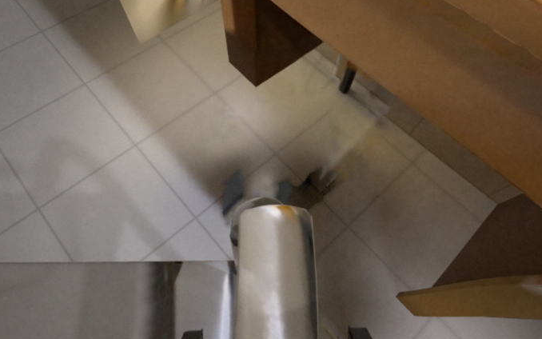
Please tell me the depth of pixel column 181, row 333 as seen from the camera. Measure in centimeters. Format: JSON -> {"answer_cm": 34.6}
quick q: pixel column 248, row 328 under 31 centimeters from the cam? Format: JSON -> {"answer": true}
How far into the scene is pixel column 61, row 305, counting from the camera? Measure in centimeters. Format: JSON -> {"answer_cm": 35.6}
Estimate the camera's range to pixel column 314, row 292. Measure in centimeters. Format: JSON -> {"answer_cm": 17.9}
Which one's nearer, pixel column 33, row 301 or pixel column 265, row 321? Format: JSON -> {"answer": "pixel column 265, row 321"}
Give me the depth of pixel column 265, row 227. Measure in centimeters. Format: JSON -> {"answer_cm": 18.7}
